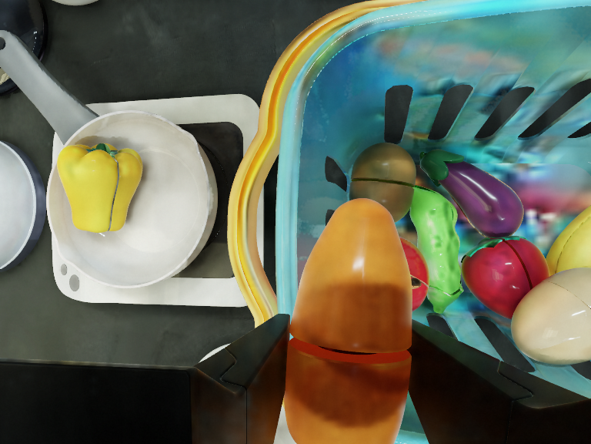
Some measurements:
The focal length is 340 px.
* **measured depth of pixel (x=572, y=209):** 239 mm.
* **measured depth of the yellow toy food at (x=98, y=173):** 208 mm.
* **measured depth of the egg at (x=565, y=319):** 165 mm.
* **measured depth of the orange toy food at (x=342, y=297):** 81 mm.
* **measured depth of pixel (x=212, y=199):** 216 mm.
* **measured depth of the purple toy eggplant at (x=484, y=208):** 220 mm.
